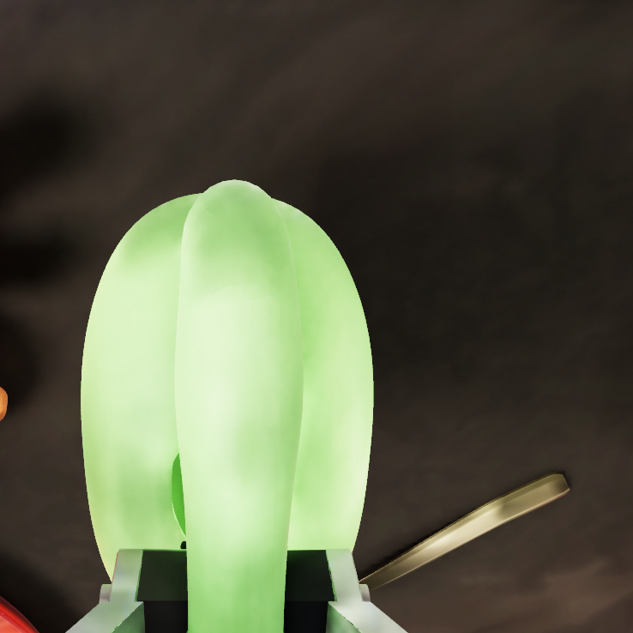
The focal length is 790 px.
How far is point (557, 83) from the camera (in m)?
0.278
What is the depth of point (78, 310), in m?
0.313
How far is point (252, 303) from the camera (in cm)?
11.7
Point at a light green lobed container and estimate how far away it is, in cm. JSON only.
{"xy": [219, 339], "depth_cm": 11.7}
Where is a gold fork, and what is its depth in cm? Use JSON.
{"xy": [431, 547], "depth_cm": 35.9}
